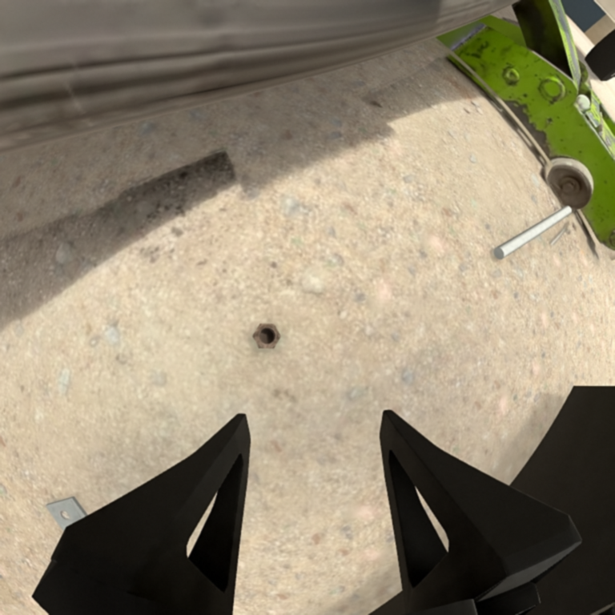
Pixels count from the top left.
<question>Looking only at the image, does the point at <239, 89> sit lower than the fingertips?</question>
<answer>no</answer>
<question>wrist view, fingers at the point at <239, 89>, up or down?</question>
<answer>up</answer>
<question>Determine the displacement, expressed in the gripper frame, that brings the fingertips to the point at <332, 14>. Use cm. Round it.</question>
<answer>right 1 cm / up 18 cm / forward 8 cm</answer>
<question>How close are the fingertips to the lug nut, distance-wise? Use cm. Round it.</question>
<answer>14 cm</answer>
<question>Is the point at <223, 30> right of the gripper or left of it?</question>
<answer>left</answer>
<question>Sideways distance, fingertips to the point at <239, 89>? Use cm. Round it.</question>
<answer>left 4 cm</answer>
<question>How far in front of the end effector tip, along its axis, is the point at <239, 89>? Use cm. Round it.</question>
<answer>10 cm</answer>
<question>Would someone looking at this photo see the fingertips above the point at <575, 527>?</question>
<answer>yes</answer>
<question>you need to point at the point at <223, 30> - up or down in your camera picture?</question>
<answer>up</answer>
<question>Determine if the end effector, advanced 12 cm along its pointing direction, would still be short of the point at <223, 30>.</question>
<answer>no</answer>
